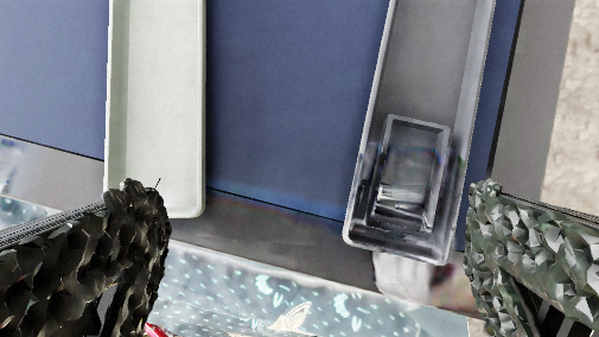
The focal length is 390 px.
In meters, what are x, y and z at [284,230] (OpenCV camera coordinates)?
(-0.007, 0.029, 0.182)

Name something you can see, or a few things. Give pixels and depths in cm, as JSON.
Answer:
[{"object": "long dark gray tray", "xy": [419, 158], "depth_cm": 18.2}]

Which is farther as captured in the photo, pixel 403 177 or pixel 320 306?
pixel 320 306

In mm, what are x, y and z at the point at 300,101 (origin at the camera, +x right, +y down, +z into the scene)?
(1, -33, 189)

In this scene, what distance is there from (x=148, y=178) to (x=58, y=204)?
4.5 centimetres

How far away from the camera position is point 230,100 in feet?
0.62

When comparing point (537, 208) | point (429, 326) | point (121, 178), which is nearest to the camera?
point (537, 208)

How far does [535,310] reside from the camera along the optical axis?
2.67 inches

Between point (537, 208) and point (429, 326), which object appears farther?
point (429, 326)

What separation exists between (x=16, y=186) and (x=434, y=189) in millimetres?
196

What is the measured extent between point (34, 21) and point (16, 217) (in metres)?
0.17

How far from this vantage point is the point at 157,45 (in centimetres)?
19.0

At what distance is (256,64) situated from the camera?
0.19 metres

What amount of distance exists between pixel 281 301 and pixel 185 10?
8.01 inches

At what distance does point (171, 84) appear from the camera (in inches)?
7.39

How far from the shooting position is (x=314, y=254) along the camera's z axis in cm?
18.1

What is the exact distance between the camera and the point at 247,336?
0.41 m

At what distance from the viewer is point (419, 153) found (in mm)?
183
